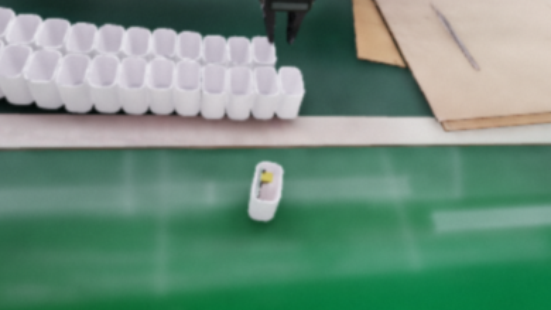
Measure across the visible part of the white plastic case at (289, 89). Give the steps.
Real size ≈ 6.0 cm
Edge pixels: (288, 118), (291, 67)
Size in the image = √((291 − 288)² + (118 − 67)²) = 51 px
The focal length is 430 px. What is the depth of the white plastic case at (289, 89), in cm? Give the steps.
Depth = focal length × real size ÷ size in the image = 430 × 6.0 ÷ 51 = 50.6 cm
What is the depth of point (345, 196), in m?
0.480
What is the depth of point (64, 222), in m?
0.397
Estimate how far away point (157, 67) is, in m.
0.478
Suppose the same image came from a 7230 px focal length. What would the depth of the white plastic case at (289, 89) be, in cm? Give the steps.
Depth = focal length × real size ÷ size in the image = 7230 × 6.0 ÷ 51 = 850.6 cm
